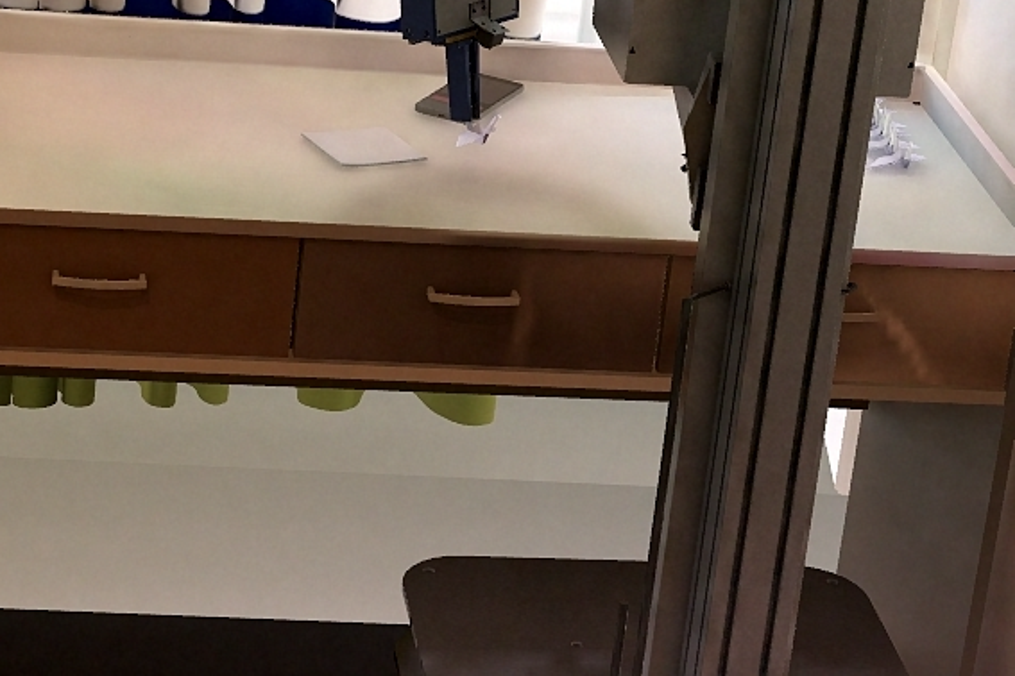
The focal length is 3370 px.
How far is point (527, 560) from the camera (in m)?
3.69
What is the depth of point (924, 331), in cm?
361.4
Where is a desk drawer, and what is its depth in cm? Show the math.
Position in the image: (589, 312)
Endpoints: (297, 297), (660, 314)
Apparent span = √((660 − 297)² + (314 − 297)²) = 363 px
Actual span ≈ 38.6 cm
Distance = focal length × actual span / apparent span = 3370 × 38.6 / 363 = 358.4 cm
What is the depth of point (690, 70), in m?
3.18
